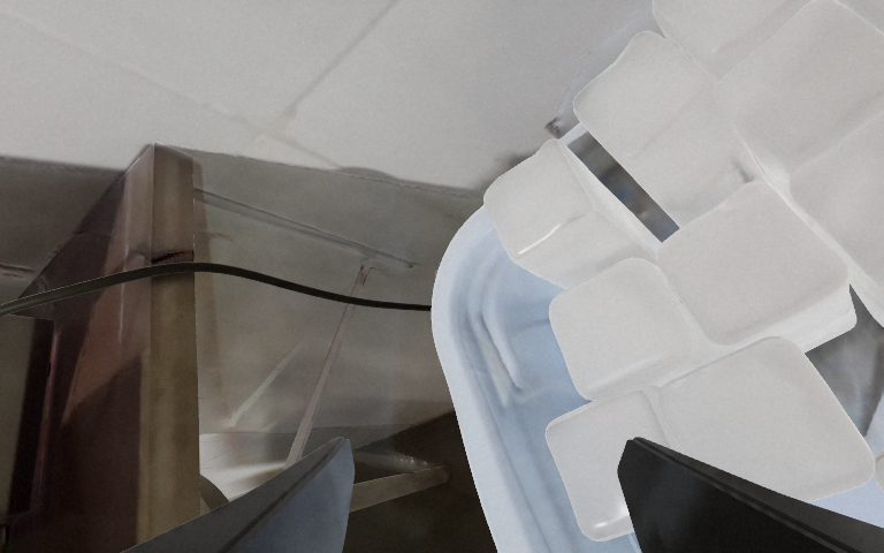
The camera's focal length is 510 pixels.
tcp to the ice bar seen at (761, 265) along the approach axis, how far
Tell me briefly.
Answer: 59 mm along the approach axis.
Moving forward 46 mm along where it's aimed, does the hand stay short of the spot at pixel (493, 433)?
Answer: yes
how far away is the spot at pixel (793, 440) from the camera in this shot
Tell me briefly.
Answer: Looks like 133 mm.
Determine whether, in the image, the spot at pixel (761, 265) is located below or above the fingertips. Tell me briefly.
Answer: The spot at pixel (761, 265) appears above the fingertips in the image.
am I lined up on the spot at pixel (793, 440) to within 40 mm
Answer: no
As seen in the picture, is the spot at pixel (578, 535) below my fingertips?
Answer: Yes.
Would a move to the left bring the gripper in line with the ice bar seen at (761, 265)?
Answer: no
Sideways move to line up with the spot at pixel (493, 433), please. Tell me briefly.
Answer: 15 mm to the right to line up with the spot at pixel (493, 433).
